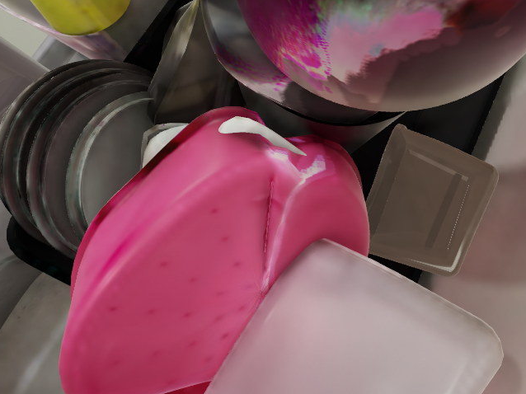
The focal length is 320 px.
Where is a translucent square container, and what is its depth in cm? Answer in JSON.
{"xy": [439, 214], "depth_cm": 25.0}
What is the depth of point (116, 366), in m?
0.157
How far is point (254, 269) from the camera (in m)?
0.182
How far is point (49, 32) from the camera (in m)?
0.292
